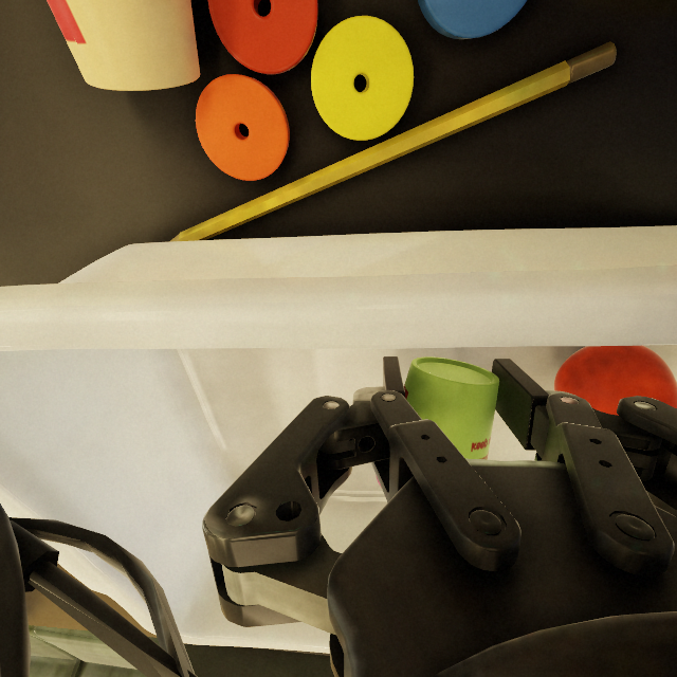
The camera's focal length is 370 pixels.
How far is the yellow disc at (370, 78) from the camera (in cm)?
12.6
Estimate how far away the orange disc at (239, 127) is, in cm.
15.0
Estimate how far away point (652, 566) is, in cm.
6.2
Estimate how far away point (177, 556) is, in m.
0.236
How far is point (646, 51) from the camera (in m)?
0.124
